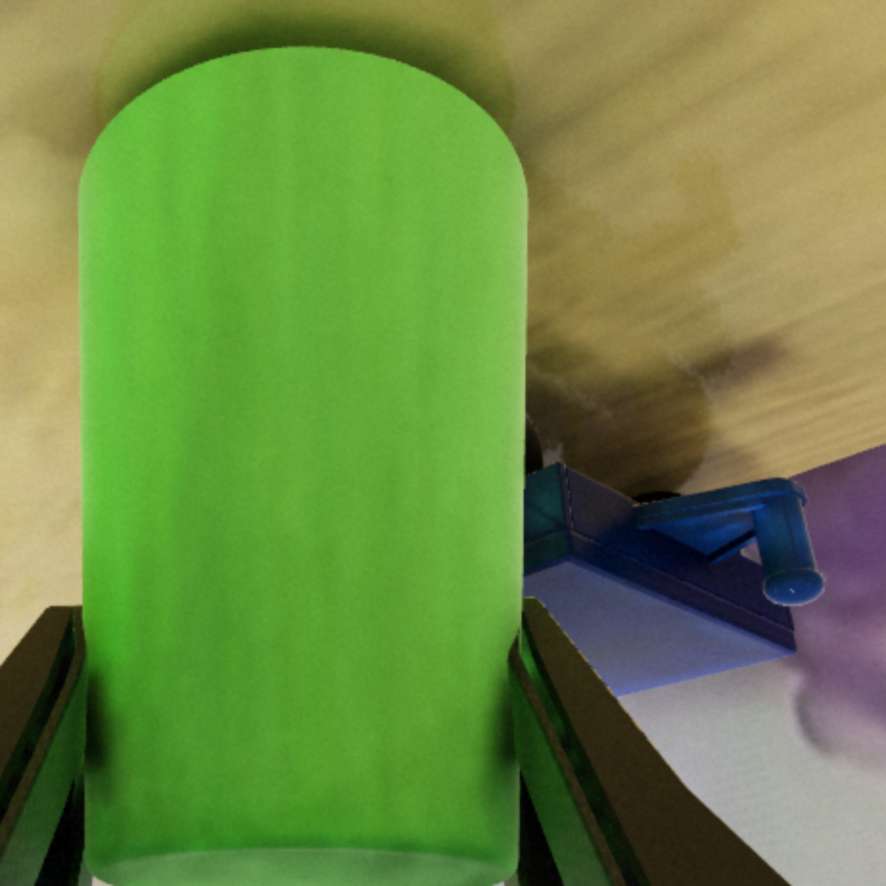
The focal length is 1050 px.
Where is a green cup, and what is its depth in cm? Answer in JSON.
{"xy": [279, 582], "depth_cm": 9.5}
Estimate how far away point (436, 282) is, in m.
0.112
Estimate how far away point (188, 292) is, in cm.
11.0
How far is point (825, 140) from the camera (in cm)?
14.4
